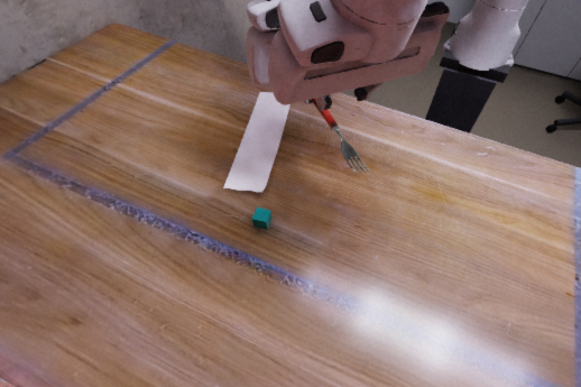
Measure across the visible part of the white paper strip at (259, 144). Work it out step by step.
Actual size ≈ 8.2 cm
Edges: (242, 138), (277, 151)
Apparent size = sqrt((277 - 242)^2 + (151 - 138)^2) = 37 px
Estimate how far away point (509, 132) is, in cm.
202.2
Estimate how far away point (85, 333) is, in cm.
43.6
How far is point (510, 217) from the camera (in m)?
0.580
